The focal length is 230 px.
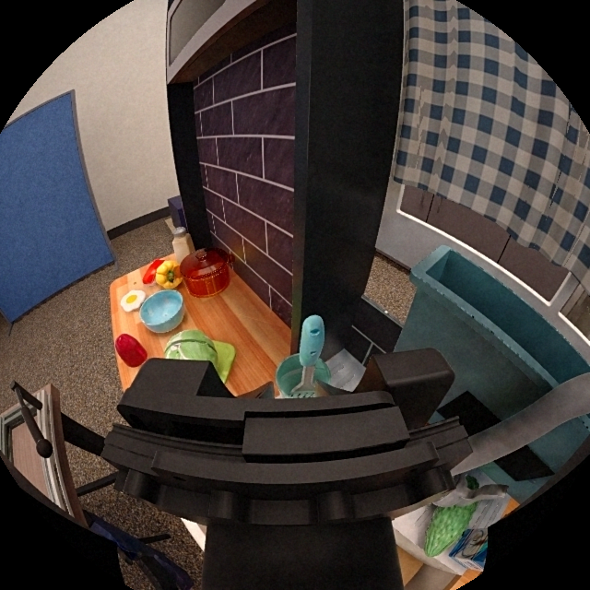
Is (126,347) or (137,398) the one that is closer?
(137,398)

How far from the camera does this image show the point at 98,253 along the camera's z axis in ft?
4.04

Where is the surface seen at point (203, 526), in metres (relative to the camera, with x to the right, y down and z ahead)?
(-0.094, 0.237, 0.137)

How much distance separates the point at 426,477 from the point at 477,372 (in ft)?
0.35

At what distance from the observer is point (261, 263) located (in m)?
0.30

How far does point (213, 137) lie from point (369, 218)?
0.26 meters

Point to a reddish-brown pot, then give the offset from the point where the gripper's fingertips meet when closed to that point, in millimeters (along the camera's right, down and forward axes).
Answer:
[217,280], offset (-119, -86, 187)

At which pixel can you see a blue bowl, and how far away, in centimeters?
(160, 310), 32.8 centimeters

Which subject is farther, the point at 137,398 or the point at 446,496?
the point at 446,496

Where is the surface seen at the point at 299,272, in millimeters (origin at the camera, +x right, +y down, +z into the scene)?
(3, -15, 149)

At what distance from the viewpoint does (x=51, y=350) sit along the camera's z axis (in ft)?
2.51

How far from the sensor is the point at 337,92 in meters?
0.08

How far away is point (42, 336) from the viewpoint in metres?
0.82

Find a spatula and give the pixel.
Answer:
(311, 347)

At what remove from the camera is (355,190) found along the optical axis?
13.1 centimetres

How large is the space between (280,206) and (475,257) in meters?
0.17

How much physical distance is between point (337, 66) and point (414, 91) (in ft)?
0.17

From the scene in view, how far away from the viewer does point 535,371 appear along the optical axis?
61 millimetres

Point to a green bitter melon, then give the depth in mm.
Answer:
(442, 511), 113 mm

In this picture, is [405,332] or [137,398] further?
[405,332]

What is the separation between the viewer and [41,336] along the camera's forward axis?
82.3 centimetres
